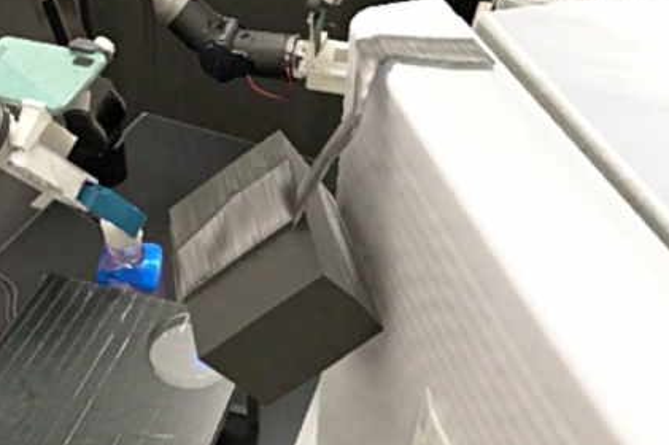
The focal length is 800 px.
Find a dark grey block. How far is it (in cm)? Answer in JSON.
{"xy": [245, 323], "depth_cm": 29.0}
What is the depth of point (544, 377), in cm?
19.5
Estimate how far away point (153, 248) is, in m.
0.93
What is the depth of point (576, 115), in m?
0.25
